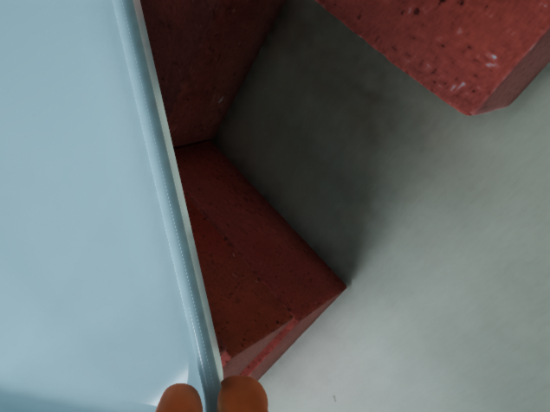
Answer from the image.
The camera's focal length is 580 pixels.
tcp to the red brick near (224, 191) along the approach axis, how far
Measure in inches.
8.2in.
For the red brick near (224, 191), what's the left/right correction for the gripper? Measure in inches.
Right 0.5in.
